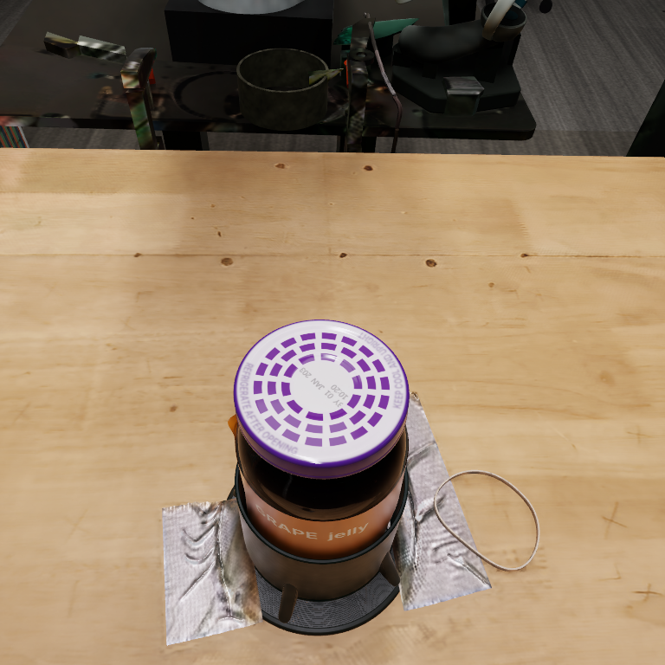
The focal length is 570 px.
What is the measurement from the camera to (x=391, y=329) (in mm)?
404

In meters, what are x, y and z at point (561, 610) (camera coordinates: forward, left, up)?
(0.290, -0.117, -0.142)

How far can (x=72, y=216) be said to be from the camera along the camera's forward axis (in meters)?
0.465

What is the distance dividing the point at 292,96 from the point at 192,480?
43.6 centimetres

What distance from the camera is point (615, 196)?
51.7 centimetres

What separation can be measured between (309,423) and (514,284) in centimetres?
29.1

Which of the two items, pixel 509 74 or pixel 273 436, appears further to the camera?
pixel 509 74

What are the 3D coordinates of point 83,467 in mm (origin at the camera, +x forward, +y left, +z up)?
(328, 144, -78)

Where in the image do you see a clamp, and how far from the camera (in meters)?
[137,69], 0.566 meters

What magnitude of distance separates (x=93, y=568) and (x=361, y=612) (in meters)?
0.139

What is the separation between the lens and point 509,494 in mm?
329

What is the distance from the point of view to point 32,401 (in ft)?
1.161

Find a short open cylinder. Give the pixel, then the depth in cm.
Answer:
(314, 107), 62.7 cm

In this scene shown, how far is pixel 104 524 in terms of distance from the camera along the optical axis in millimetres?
308

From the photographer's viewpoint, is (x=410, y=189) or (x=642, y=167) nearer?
(x=410, y=189)

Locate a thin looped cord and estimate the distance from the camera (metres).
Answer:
[471, 471], 0.334 metres

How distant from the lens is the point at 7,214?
0.463 meters

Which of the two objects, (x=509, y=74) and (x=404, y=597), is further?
(x=509, y=74)

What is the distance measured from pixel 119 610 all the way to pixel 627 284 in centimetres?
41.2

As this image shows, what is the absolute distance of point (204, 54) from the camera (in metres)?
0.714

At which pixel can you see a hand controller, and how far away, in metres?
(500, 18), 0.606 metres
